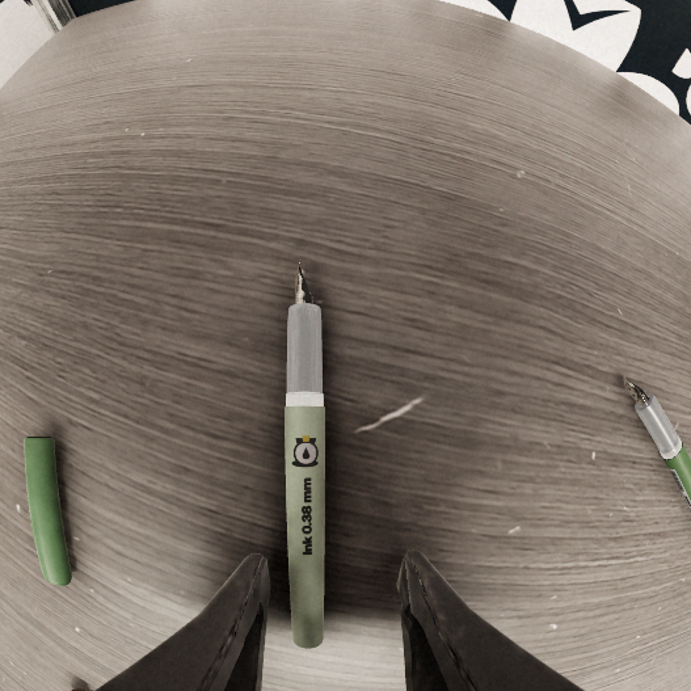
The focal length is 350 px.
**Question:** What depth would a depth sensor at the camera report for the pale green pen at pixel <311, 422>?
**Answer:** Approximately 0.097 metres

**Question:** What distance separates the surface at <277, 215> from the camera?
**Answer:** Approximately 0.125 metres

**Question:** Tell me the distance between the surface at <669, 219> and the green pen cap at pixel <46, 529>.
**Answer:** Approximately 0.340 metres

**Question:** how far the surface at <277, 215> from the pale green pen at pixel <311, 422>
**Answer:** Approximately 0.078 metres

